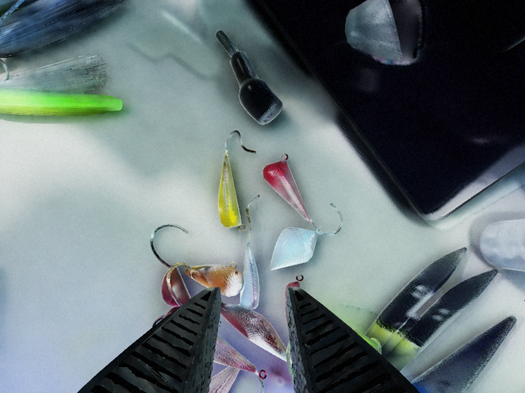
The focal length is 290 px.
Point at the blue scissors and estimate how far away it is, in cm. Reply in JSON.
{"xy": [441, 377], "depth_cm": 15.8}
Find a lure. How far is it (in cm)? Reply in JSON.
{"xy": [62, 89], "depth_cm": 17.1}
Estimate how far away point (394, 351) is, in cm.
15.9
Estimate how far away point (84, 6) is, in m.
0.17
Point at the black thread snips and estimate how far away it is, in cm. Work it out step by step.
Position in the image: (405, 327)
Edge pixels: (409, 282), (450, 323)
Span in pixels = sqrt((450 - 409)^2 + (323 - 282)^2) = 58 px
Physical span ≈ 3.1 cm
Depth = focal length * physical span / span in pixels = 290 * 3.1 / 58 = 15.5 cm
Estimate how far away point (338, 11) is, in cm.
17.8
